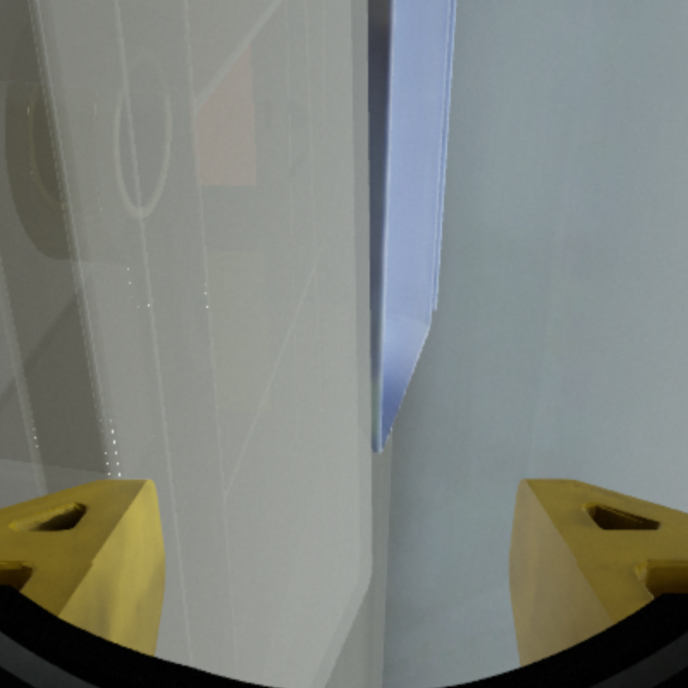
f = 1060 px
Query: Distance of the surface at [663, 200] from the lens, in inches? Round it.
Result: The camera is 38 in from the surface at [663, 200].
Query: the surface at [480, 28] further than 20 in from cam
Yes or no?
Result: Yes
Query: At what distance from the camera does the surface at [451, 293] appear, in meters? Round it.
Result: The depth is 1.07 m.
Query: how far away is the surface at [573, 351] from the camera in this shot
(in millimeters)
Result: It's roughly 1082 mm from the lens.
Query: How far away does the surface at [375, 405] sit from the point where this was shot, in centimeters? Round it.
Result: Depth: 30 cm.
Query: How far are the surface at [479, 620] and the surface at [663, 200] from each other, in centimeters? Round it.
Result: ~60 cm
